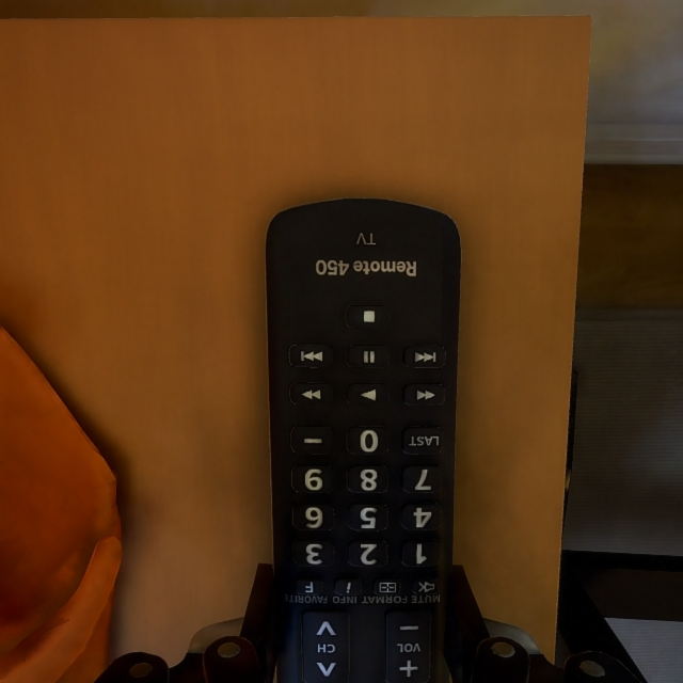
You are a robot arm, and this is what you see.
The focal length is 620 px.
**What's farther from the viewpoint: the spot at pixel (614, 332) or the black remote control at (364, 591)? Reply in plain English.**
It would be the spot at pixel (614, 332).

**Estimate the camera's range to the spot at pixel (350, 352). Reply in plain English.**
6.3 in, roughly.

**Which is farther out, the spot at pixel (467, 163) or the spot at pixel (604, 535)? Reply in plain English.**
The more distant is the spot at pixel (604, 535).

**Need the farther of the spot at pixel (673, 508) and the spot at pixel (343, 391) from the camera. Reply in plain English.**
The spot at pixel (673, 508) is further away.

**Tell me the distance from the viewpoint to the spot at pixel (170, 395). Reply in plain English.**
7.6 in or so.

